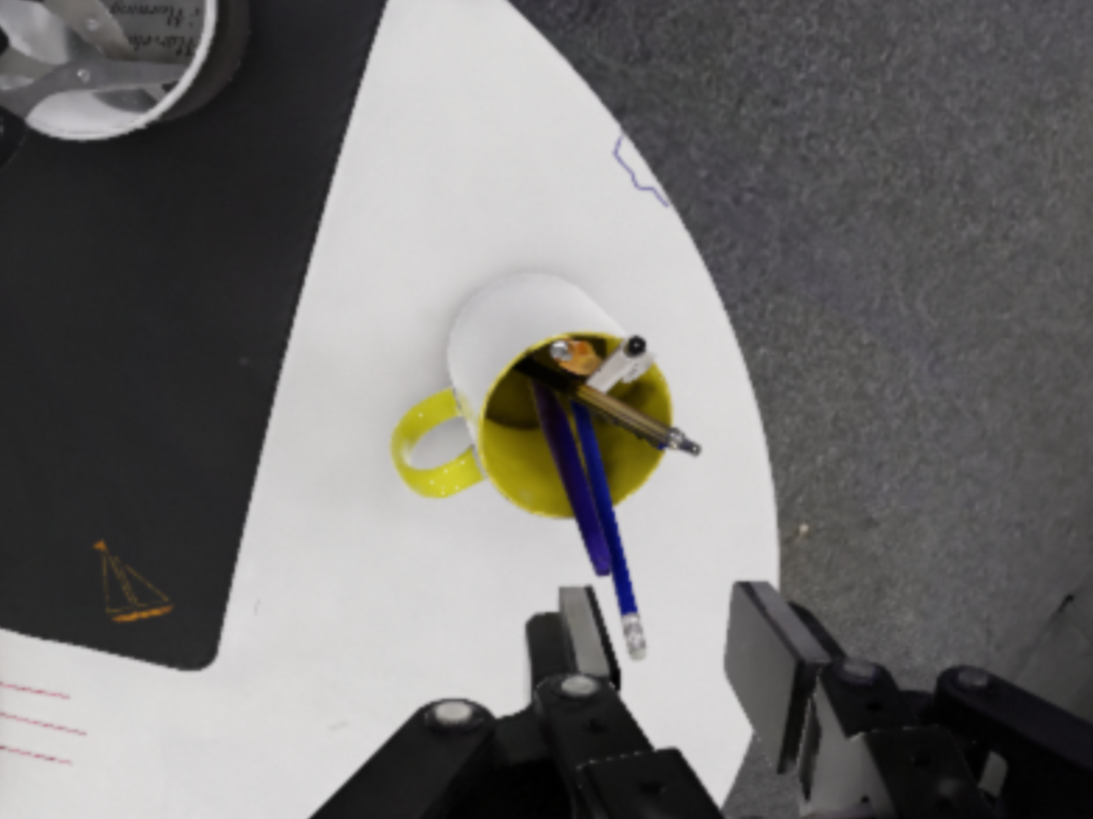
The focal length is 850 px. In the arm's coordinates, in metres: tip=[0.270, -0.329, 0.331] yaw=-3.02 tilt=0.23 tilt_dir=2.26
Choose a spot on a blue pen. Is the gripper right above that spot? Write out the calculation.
Blue pen: at (554, 429)
Spot straight below the gripper: (481, 286)
Offset right in the picture ≈ 0.022 m
Offset up in the picture ≈ -0.048 m
Picture right, in the arm's axes = (cos(yaw), sin(yaw)) = (cos(-3.02), sin(-3.02)) = (-0.993, -0.121)
Picture up, in the arm's axes = (-sin(yaw), cos(yaw)) = (0.121, -0.993)
Move = offset right × picture right + offset up × picture up = 0.022 × (-0.993, -0.121) + (-0.048) × (0.121, -0.993) = (-0.028, 0.045) m
Goal = tip + move = (0.270, -0.329) + (-0.028, 0.045) = (0.242, -0.284) m
Length of the move = √((-0.028)² + 0.045²) = 0.053 m
Lined up (within 0.02 m)? 0.053 ≥ 0.02, so no
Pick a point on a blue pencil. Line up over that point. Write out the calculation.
Blue pencil: at (630, 613)
Spot straight below the gripper: (481, 286)
Offset right in the picture ≈ 0.037 m
Offset up in the picture ≈ -0.092 m
Picture right, in the arm's axes = (cos(yaw), sin(yaw)) = (cos(-3.02), sin(-3.02)) = (-0.993, -0.121)
Picture up, in the arm's axes = (-sin(yaw), cos(yaw)) = (0.121, -0.993)
Move = offset right × picture right + offset up × picture up = 0.037 × (-0.993, -0.121) + (-0.092) × (0.121, -0.993) = (-0.048, 0.087) m
Goal = tip + move = (0.270, -0.329) + (-0.048, 0.087) = (0.222, -0.242) m
Length of the move = √((-0.048)² + 0.087²) = 0.099 m
Lined up to begin with (within 0.02 m)? 0.099 ≥ 0.02, so no
